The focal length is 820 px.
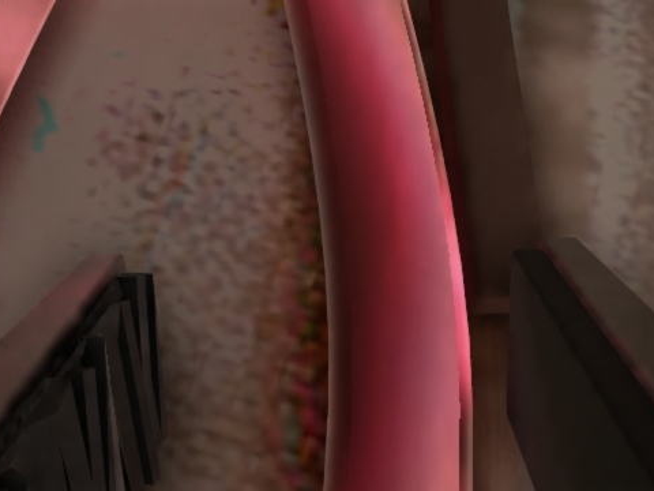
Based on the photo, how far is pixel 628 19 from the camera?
11.9 cm

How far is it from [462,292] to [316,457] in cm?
2.6

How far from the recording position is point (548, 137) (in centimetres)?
11.2

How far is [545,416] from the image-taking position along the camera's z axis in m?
0.070

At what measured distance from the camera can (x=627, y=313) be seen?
6.5 centimetres

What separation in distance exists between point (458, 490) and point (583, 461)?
2.6cm

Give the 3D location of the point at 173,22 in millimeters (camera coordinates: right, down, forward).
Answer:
(-22, -32, 118)

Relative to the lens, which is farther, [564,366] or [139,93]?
[139,93]

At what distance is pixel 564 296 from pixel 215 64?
6.5 cm

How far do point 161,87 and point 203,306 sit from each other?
0.032m

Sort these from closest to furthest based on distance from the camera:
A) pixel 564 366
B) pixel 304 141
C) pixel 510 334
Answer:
pixel 564 366
pixel 510 334
pixel 304 141

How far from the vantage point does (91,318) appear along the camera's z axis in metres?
0.069

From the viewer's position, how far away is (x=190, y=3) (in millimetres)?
119

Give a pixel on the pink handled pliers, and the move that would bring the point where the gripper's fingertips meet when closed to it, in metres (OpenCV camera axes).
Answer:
(417, 434), offset (0.008, 0.009, -0.004)

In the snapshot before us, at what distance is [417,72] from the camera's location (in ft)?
0.324

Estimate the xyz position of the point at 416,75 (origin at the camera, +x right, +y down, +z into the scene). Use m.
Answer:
(0.011, -0.020, 0.098)

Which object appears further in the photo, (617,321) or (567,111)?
(567,111)

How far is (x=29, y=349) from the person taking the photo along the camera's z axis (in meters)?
0.063
